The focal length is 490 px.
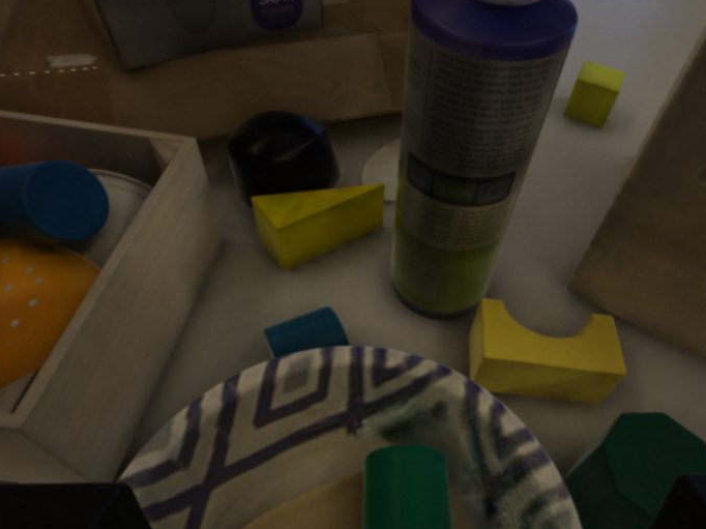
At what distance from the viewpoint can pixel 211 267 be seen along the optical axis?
10.19 inches

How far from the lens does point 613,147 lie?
327 millimetres

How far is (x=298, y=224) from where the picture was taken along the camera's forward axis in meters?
0.24

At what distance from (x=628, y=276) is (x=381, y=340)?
0.12 meters

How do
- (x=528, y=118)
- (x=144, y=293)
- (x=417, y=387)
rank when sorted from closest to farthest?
1. (x=528, y=118)
2. (x=417, y=387)
3. (x=144, y=293)

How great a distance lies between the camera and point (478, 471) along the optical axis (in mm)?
171

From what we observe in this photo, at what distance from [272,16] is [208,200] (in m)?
0.12

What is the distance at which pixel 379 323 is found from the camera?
9.28 inches

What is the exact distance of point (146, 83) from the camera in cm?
27.8

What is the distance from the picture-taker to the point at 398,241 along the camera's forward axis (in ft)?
0.71

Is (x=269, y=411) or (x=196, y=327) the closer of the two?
(x=269, y=411)

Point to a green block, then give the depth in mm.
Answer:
[419, 506], 146 mm

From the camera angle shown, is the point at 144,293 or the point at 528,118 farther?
the point at 144,293

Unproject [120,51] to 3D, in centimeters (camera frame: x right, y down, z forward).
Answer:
(-11.3, -10.4, 26.8)

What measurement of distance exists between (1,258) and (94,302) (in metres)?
0.05

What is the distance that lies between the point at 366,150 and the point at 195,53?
0.11 m

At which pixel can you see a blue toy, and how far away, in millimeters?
[59,197], 192 millimeters

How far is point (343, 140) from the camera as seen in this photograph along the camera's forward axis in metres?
0.33

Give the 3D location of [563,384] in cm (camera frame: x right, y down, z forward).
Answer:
(8.9, 5.1, 19.6)
